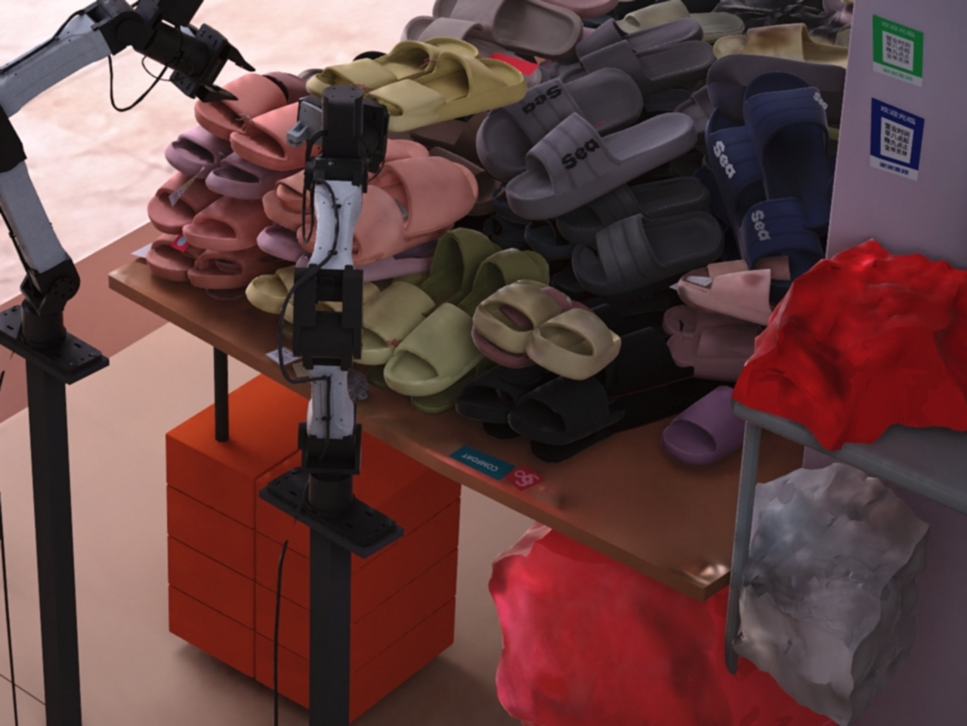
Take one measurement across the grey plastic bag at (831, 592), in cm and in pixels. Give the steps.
Actual size ≈ 24.0 cm
Edges: (740, 577), (916, 607)
Size in the image = √((916 − 740)² + (607 − 577)²) = 179 px
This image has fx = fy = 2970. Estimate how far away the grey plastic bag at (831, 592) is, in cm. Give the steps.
Distance from the camera = focal length × actual size / size in the image = 2970 × 24.0 / 179 = 398.2 cm
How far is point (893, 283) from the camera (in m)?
3.915
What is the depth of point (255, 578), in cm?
493.9
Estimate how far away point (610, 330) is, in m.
4.330
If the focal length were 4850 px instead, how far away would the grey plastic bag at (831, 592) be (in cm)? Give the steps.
Distance from the camera = focal length × actual size / size in the image = 4850 × 24.0 / 179 = 650.3 cm
